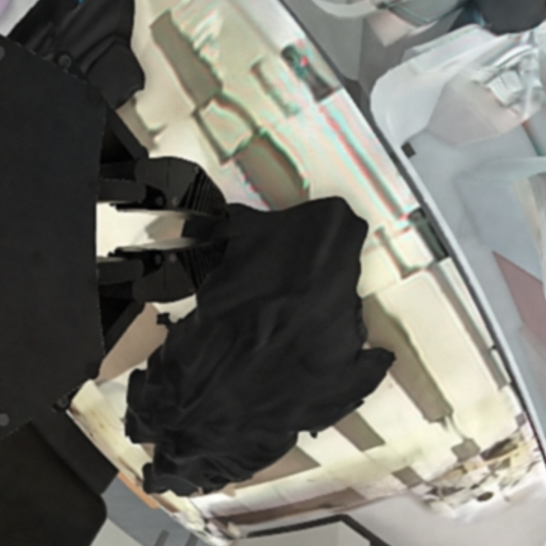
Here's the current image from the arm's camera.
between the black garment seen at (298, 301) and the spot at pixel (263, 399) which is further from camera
The spot at pixel (263, 399).
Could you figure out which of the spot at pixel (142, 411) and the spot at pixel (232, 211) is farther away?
The spot at pixel (142, 411).
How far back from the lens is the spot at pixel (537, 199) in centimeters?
26.5 cm.
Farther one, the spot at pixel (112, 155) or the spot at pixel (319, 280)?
The spot at pixel (319, 280).
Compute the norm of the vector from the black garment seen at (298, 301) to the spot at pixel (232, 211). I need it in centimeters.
6.8 cm.
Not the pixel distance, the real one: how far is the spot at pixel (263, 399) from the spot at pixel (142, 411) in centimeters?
13.2 cm.
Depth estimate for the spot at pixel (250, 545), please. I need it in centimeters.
34.6 cm.
